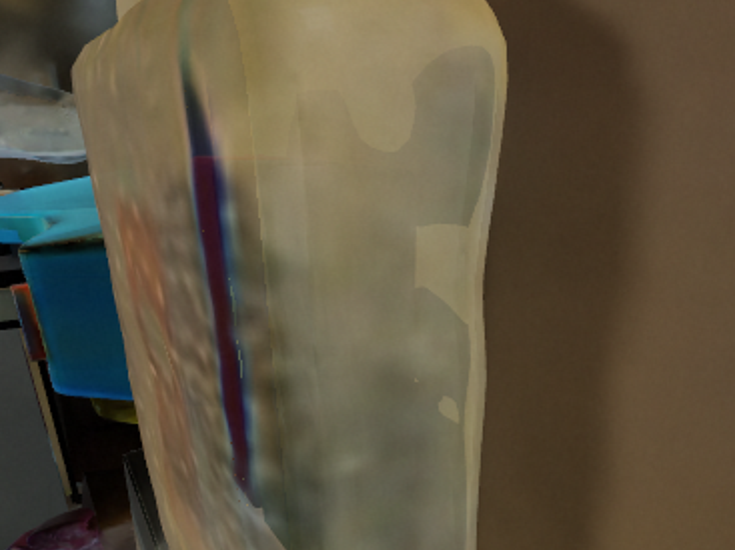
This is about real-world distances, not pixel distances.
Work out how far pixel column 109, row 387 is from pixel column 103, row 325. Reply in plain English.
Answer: Close to 24 mm.
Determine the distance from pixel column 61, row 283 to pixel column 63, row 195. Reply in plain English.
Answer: 114 mm or so.
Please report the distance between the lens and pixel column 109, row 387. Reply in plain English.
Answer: The camera is 222 mm from pixel column 109, row 387.
